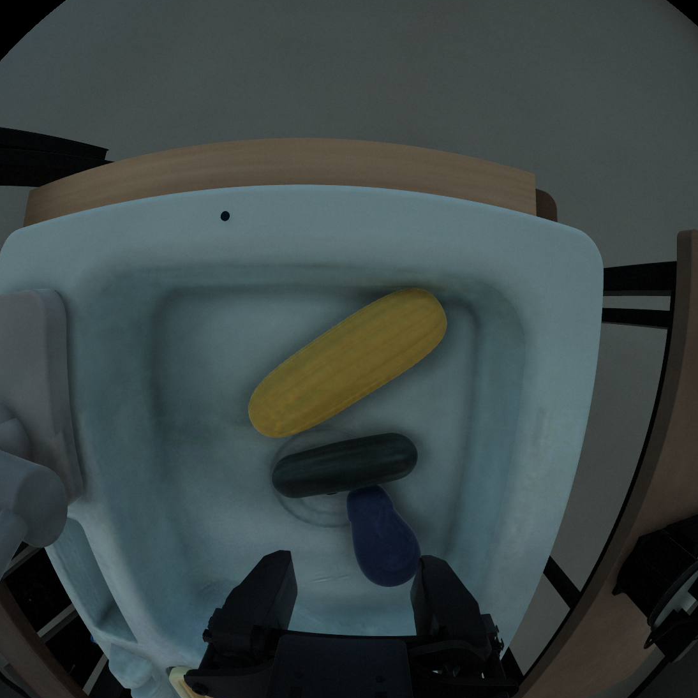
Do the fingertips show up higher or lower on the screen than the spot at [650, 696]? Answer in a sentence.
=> In the camera image, the fingertips appear higher than the spot at [650, 696].
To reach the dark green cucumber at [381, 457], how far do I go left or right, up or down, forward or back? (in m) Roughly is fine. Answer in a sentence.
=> Getting the fingertips onto the dark green cucumber requires moving 0.01m to the right, 0.04m up and 0.03m forward.
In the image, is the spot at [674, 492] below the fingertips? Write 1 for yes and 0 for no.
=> 0.
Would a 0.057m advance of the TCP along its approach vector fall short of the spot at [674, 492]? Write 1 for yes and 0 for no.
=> 1
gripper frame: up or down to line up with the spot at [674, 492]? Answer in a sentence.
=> In gripper coordinates, the vertical direction toward the spot at [674, 492] is down.
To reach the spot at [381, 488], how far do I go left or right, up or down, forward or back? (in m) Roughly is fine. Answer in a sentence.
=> I can touch the spot at [381, 488] with my fingertips by moving 0.01m to the right, 0.02m up and 0.04m forward.
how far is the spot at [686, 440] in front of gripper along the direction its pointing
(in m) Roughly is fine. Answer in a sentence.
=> To be level with the spot at [686, 440], the gripper must still advance 0.12m.
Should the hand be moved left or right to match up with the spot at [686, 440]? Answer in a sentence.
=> With respect to the fingers, the spot at [686, 440] is located on the right.
